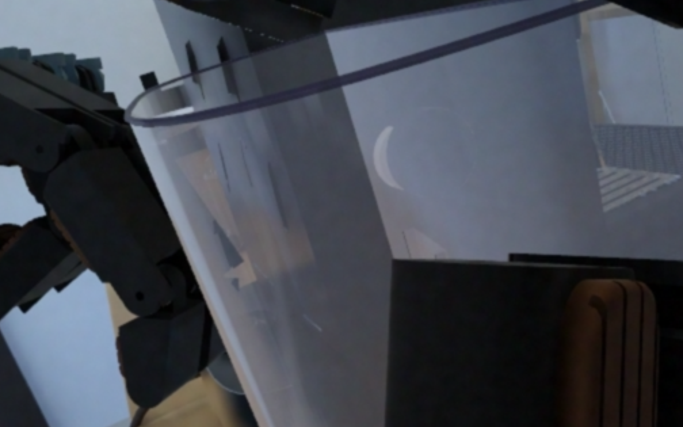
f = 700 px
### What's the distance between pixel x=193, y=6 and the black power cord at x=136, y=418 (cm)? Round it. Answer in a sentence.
Pixel x=193, y=6 and the black power cord at x=136, y=418 sit about 33 centimeters from each other.

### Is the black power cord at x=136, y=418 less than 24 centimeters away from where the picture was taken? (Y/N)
N

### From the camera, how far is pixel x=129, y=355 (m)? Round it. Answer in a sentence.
In camera coordinates, pixel x=129, y=355 has a depth of 0.19 meters.

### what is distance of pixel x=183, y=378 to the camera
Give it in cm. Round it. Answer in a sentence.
The z-distance from the camera to pixel x=183, y=378 is 20 centimeters.

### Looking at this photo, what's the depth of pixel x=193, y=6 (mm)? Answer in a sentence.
The z-distance from the camera to pixel x=193, y=6 is 240 millimeters.

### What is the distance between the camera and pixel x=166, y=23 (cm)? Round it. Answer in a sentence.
Along the camera's viewing axis, pixel x=166, y=23 is 48 centimeters out.

